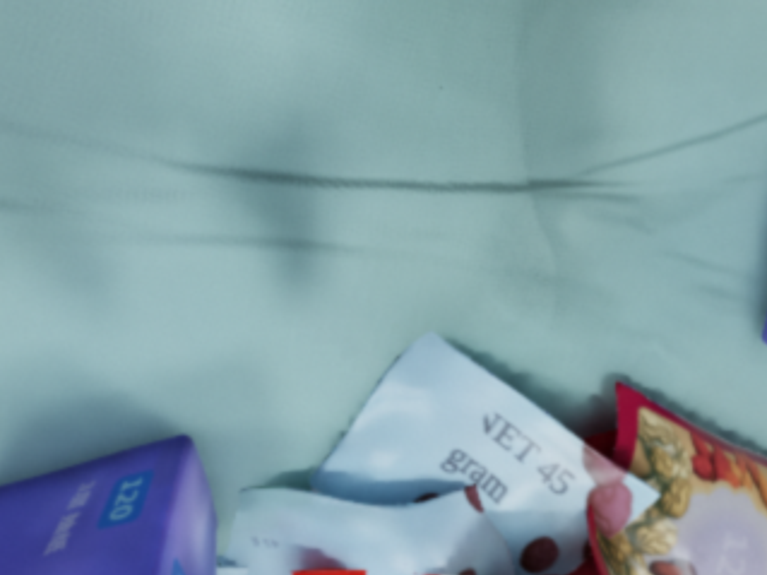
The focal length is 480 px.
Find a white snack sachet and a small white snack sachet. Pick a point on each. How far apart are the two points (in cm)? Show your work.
White snack sachet: pixel (405, 448), depth ≈ 24.3 cm
Small white snack sachet: pixel (294, 516), depth ≈ 25.2 cm
Gap across the image ≈ 6.9 cm
Depth gap = 25.2 - 24.3 = 0.9 cm
Straight-line distance = √(gap across the image² + depth gap²) = √(6.9² + 0.9²) = 7.0 cm
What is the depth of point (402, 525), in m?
0.234
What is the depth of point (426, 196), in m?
0.207
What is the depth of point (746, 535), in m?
0.258
